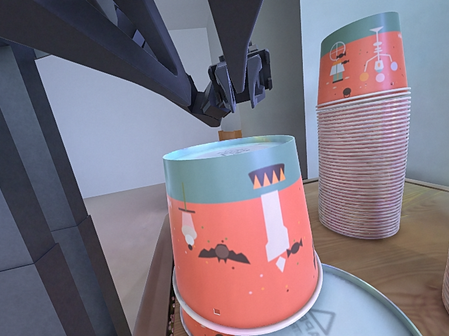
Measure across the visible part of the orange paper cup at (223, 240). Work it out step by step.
True size ~ 12.2 cm
Edge pixels: (173, 249), (310, 226)
Size in pixels = sqrt((310 - 173)**2 + (249 - 226)**2) = 139 px
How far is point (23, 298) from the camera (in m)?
0.233
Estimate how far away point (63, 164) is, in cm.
31.6
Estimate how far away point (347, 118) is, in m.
0.364
